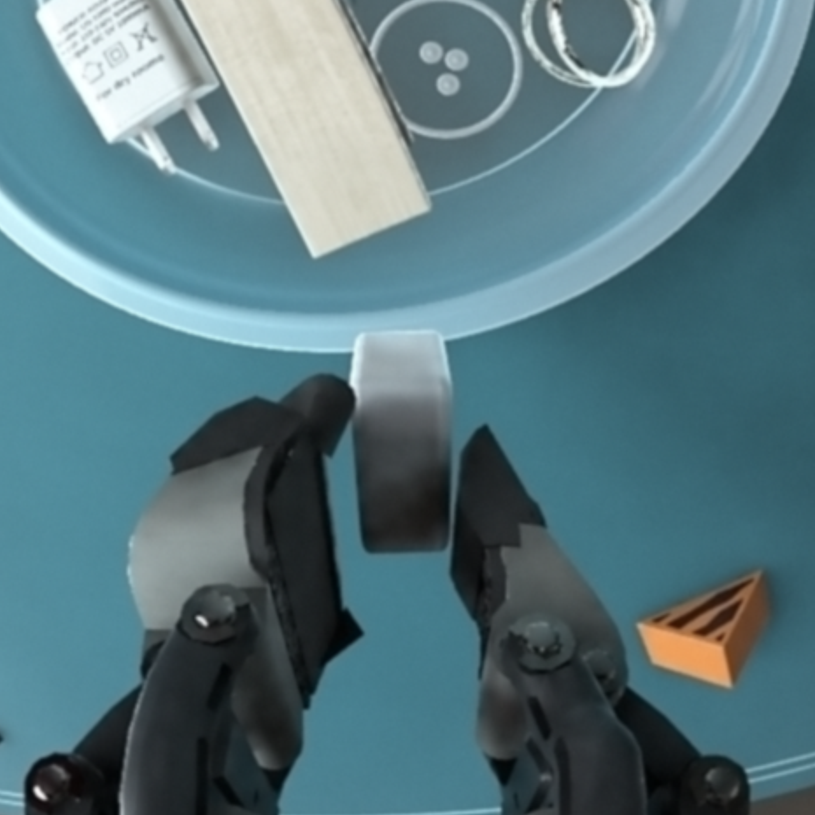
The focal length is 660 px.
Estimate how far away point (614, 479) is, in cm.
22.1
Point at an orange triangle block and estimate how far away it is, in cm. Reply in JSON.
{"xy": [714, 635], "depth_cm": 23.3}
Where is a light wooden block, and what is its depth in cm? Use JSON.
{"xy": [319, 156], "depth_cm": 13.4}
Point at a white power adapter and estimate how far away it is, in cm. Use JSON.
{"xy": [111, 62], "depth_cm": 12.6}
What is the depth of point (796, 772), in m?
0.344
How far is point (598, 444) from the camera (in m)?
0.214
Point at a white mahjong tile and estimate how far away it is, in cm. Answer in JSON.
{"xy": [416, 386], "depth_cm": 11.5}
